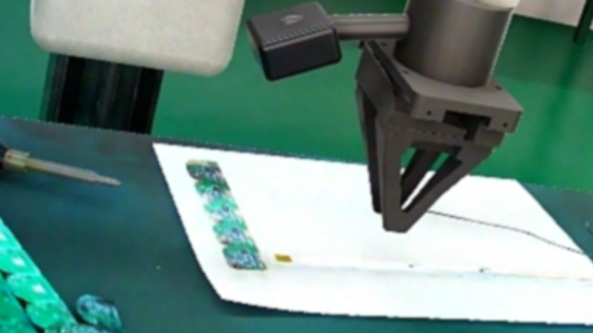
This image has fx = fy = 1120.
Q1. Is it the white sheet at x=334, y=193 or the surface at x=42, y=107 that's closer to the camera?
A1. the white sheet at x=334, y=193

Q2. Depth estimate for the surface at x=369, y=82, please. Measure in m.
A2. 0.633 m.

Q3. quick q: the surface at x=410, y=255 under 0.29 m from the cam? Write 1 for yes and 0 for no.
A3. 0

